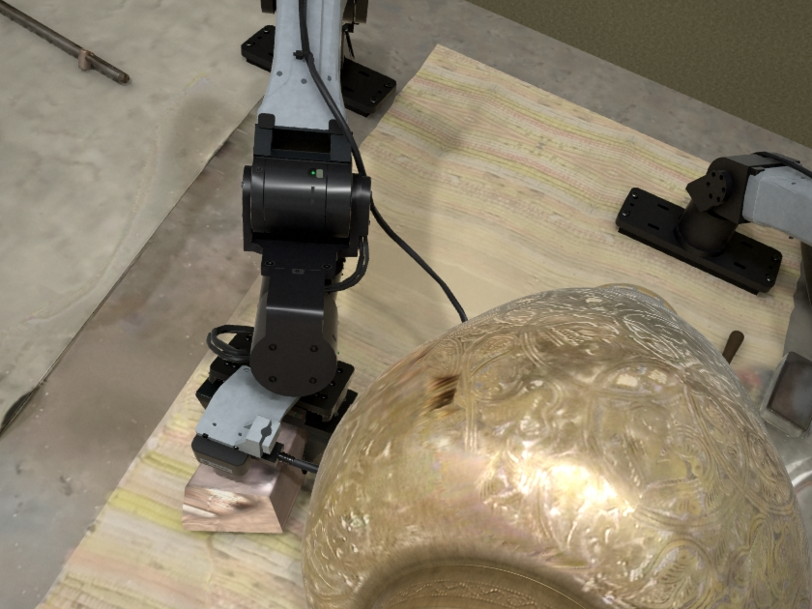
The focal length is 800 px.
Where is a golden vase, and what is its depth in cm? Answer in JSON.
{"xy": [508, 542], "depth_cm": 39.7}
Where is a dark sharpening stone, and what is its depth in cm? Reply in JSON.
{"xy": [797, 397], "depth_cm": 84.2}
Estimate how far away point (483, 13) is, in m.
1.21
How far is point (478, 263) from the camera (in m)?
0.90
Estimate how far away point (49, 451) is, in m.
0.69
